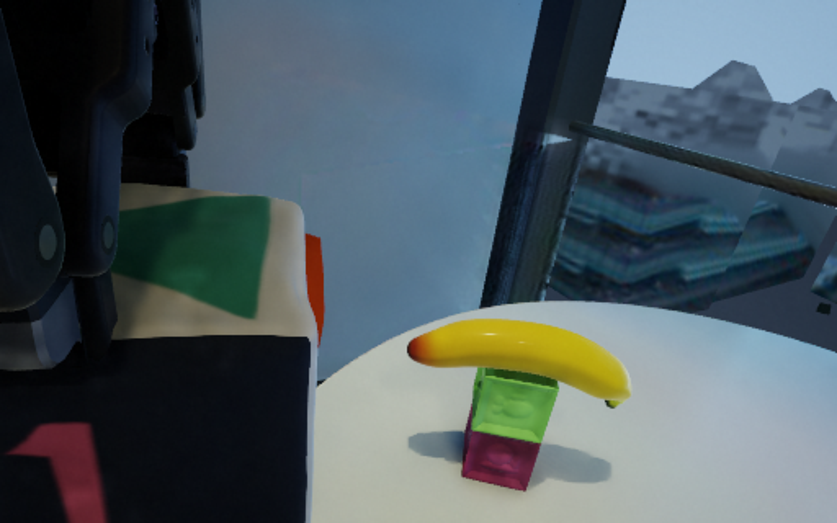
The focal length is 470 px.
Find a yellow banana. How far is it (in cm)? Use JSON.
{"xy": [541, 358], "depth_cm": 32.8}
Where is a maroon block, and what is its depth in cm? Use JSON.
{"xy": [491, 468], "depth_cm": 38.1}
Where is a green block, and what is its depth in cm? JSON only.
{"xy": [492, 393], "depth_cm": 34.9}
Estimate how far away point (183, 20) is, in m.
0.109
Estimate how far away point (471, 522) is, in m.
0.351
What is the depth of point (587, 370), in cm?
33.0
